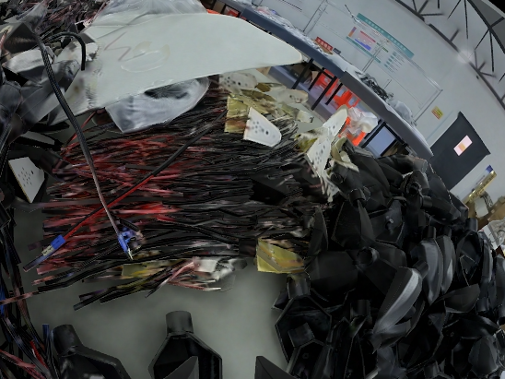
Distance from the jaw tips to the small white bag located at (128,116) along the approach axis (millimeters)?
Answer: 78 mm forward.
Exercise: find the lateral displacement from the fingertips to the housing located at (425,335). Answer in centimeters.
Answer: 20.3 cm to the right to line up with the housing located at (425,335).
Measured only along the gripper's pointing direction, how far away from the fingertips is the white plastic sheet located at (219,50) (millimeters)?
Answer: The white plastic sheet located at (219,50) is 141 mm ahead.
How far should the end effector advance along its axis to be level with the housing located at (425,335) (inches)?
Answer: 2.7 in or so.
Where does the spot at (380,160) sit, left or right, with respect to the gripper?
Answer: Right!
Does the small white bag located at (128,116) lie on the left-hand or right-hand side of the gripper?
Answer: Going by the photo, left.
